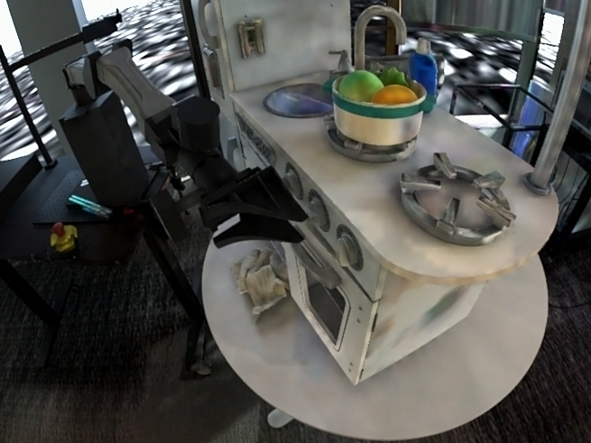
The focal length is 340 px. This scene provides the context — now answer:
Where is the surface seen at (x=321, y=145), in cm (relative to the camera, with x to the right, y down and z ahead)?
(3.7, -10.7, 46.9)

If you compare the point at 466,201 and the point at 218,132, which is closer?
the point at 466,201

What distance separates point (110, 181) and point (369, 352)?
33.24 inches

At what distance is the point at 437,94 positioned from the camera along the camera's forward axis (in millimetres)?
1721

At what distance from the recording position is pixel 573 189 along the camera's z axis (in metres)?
1.405

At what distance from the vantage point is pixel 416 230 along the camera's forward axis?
336mm

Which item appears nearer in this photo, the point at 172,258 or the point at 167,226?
the point at 167,226

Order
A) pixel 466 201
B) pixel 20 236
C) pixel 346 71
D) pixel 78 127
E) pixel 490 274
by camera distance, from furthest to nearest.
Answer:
1. pixel 20 236
2. pixel 78 127
3. pixel 346 71
4. pixel 466 201
5. pixel 490 274

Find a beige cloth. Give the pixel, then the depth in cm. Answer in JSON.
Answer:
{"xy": [258, 269], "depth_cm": 83.0}

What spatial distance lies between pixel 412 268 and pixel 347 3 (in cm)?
61.1

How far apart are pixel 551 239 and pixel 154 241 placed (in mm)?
2052

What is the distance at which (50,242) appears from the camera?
35.07 inches

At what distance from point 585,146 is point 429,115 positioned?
151.1 cm

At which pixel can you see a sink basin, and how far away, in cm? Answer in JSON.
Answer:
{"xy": [287, 106], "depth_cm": 65.5}

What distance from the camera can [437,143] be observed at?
460 millimetres

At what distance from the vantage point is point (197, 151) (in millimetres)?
440

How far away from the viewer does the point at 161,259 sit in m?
1.202

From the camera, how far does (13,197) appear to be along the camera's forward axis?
1.076 meters

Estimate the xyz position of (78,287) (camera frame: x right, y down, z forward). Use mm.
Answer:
(-1346, 400, 1775)
